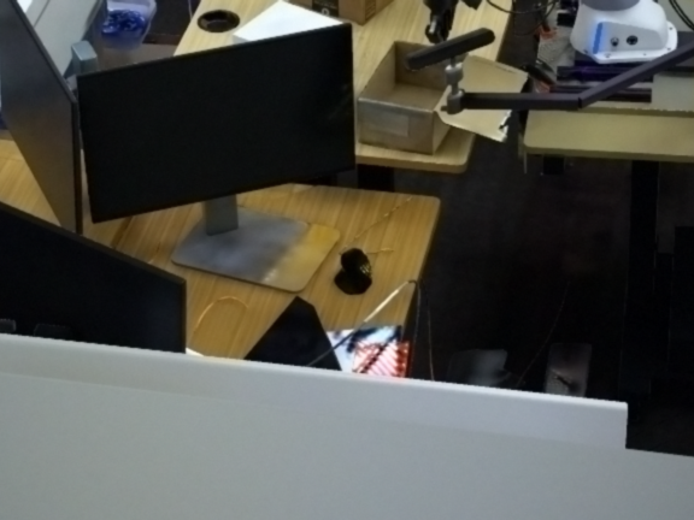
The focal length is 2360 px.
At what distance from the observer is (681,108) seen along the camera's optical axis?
4841 millimetres

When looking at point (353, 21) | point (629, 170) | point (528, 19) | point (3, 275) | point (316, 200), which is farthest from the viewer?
point (528, 19)

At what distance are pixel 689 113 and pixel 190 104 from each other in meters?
1.095

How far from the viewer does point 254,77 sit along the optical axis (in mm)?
4379

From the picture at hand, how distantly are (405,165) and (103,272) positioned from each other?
1.095 m

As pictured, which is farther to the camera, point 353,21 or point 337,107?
point 353,21

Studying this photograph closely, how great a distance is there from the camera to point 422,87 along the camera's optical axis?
16.114 feet

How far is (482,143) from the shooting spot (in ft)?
20.284

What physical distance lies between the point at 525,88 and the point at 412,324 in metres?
0.838

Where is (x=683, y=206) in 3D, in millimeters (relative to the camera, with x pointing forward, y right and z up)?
(5942, 845, 135)

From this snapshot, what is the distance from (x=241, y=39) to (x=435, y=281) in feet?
3.736

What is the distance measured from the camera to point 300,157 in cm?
452.4

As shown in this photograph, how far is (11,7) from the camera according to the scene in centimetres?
454.8

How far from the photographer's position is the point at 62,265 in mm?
3825

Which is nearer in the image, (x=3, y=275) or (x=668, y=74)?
(x=3, y=275)

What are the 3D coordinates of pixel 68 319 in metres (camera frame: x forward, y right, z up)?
(3.893, -0.461, -0.099)

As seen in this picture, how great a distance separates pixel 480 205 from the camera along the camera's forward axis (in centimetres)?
596.7

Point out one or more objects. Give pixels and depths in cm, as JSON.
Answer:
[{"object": "monitor", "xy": [228, 96], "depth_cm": 438.5}]
